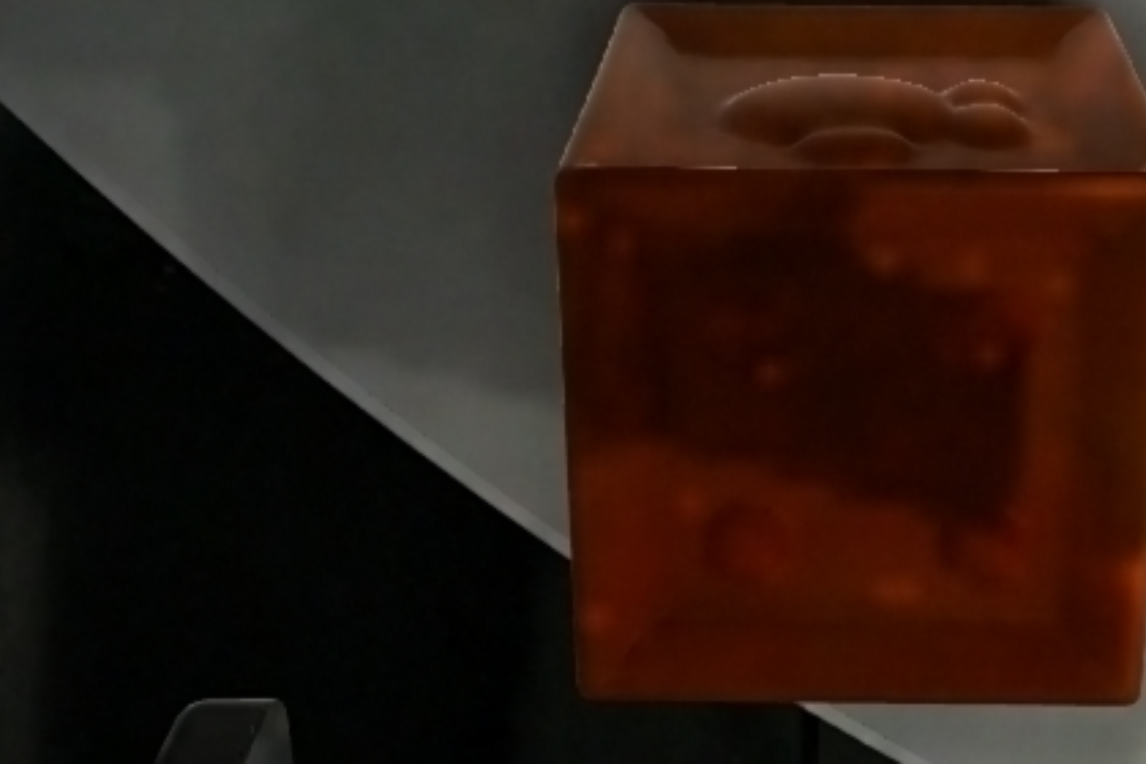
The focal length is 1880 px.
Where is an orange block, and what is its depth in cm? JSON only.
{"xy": [939, 451], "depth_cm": 17.1}
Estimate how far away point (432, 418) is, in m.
0.227
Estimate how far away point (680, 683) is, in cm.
17.6
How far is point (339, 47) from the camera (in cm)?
21.0
